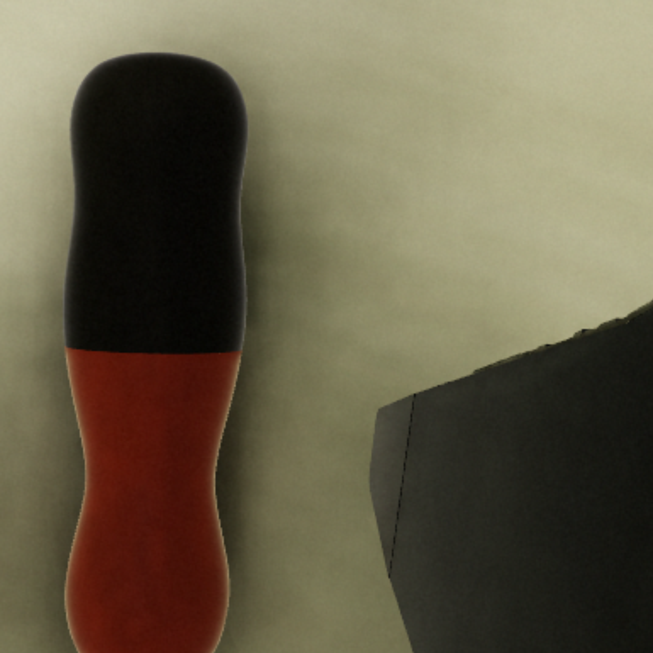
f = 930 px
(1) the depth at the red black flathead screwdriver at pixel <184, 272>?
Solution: 139 mm
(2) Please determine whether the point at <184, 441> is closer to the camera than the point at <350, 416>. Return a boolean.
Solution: True
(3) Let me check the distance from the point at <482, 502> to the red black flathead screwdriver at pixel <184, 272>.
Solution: 72 mm
